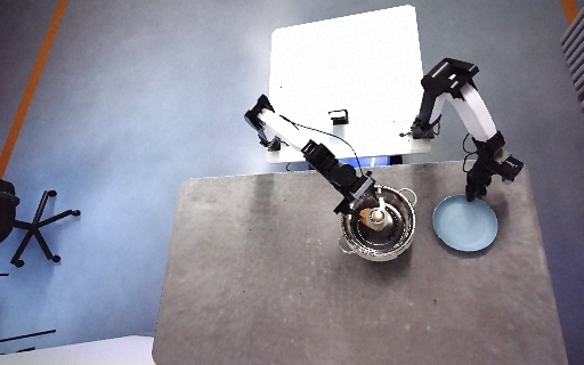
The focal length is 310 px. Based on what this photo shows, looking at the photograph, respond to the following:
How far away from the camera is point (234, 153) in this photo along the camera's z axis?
2344 mm

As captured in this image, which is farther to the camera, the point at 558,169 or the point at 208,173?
the point at 208,173

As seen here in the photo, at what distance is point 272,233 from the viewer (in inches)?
49.42

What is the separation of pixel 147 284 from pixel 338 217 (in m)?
1.619

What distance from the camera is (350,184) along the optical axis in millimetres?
844

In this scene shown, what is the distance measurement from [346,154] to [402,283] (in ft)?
1.731

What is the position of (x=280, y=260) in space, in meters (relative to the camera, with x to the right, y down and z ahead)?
(-0.046, 0.301, 1.209)

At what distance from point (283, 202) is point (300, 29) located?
2.855ft

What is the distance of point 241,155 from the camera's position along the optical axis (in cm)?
232.1

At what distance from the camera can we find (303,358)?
107.3cm

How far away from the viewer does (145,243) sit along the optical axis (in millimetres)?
2282

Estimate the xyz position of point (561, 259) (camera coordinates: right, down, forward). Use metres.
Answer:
(1.375, 0.392, 1.599)

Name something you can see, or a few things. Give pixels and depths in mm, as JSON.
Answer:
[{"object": "cooking pot", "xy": [382, 257], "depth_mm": 1006}, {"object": "blue plate", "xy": [447, 221], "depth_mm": 1095}]

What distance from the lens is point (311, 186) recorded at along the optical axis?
1.278 m

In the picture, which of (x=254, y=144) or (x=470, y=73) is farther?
(x=254, y=144)

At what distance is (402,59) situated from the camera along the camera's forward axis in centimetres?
134.1

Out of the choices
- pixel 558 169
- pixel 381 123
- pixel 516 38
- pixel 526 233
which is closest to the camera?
pixel 526 233

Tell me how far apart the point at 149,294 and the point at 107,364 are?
3.210 feet
